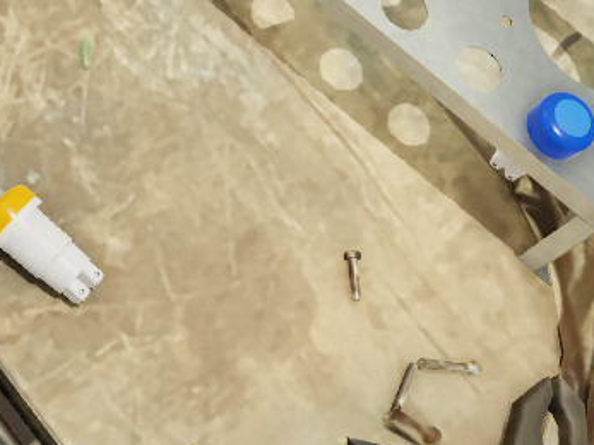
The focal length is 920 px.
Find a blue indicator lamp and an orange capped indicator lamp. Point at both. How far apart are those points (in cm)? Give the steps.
Blue indicator lamp: at (564, 130), depth ≈ 37.4 cm
Orange capped indicator lamp: at (36, 250), depth ≈ 34.8 cm
Gap in the image plane ≈ 21.4 cm
Depth gap = 37.4 − 34.8 = 2.6 cm
Straight-line distance = √(gap in the image plane² + depth gap²) = √(21.4² + 2.6²) = 21.6 cm
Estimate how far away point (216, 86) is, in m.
0.42
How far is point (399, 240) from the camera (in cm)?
42.1
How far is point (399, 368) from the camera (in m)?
0.40
